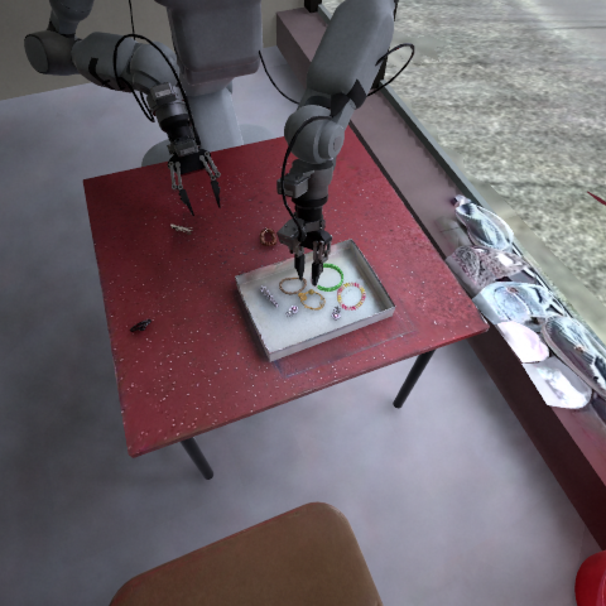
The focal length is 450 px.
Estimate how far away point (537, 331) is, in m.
1.445
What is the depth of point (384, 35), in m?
0.742
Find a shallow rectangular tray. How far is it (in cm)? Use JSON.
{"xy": [283, 336], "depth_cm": 95.8}
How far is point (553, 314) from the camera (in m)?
1.437
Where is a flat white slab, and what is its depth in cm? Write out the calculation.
Location: (544, 374)
Edges: (541, 396), (569, 368)
Size in pixels = sqrt((569 - 541)^2 + (396 - 368)^2) = 40 px
True size: about 12.4 cm
Depth = focal length * true size / size in pixels = 450 * 12.4 / 40 = 139.5 cm
